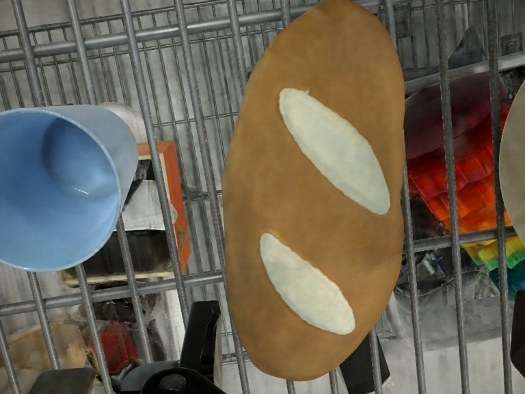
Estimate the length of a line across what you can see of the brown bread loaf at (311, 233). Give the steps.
True span ~ 13.4 cm
Endpoints: (311, 380), (313, 6)
Span in the image = sqrt((313 - 311)**2 + (380 - 6)**2) = 374 px
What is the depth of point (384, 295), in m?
0.21
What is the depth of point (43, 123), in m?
0.22
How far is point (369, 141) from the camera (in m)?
0.19
